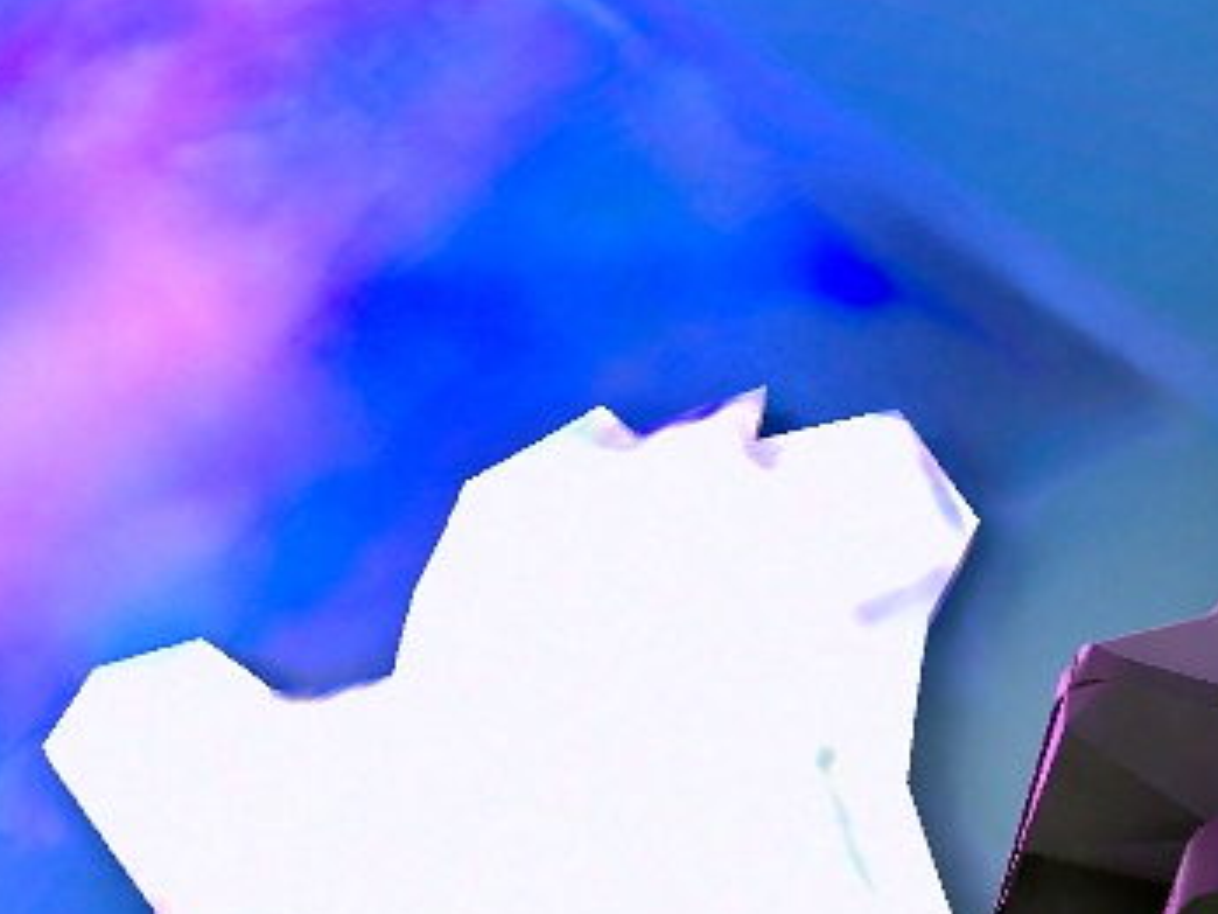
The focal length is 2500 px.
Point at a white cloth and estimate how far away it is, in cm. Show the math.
Location: (719, 842)
Edges: (95, 825), (905, 778)
Size in the image = sqrt((905 - 95)^2 + (825 - 778)^2) = 811 px
True size: about 14.1 cm
Depth = focal length * true size / size in the image = 2500 * 14.1 / 811 = 43.5 cm
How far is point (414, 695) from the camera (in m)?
0.44
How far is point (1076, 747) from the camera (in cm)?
26.5
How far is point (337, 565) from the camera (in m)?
0.46
